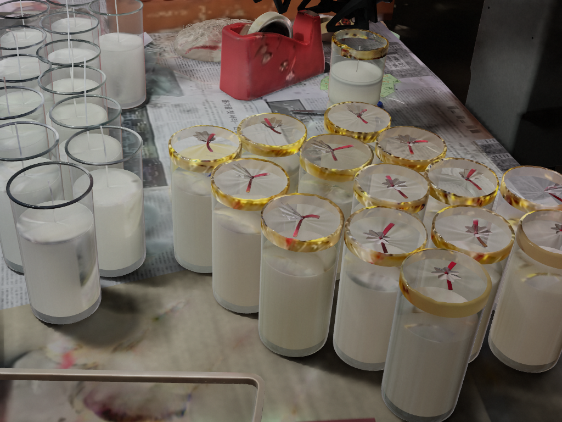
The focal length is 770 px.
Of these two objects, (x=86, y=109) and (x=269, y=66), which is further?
(x=269, y=66)

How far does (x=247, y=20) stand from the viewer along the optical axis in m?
1.418

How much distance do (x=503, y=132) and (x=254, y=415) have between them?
34.74 inches

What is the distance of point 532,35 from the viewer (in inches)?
48.48

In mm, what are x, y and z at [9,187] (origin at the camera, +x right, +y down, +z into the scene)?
(-261, -23, 738)

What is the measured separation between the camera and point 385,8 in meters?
1.546

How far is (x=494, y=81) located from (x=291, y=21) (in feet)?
1.365

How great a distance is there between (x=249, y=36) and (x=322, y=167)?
47.1 cm

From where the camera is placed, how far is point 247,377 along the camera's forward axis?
0.658 metres

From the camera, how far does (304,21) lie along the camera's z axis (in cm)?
130.4

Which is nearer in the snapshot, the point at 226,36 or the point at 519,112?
the point at 226,36

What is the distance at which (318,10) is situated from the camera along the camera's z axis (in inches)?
53.79

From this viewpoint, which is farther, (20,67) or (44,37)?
(44,37)

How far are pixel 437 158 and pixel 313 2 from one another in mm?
764

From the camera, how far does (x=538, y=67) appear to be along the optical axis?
123.8 cm

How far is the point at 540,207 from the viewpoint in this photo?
0.769m

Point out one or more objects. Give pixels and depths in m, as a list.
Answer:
- wrapped candle (287, 275): 0.723 m
- red tape dispenser (241, 61): 1.213 m

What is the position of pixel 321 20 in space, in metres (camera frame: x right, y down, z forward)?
(0.079, -0.369, 1.487)
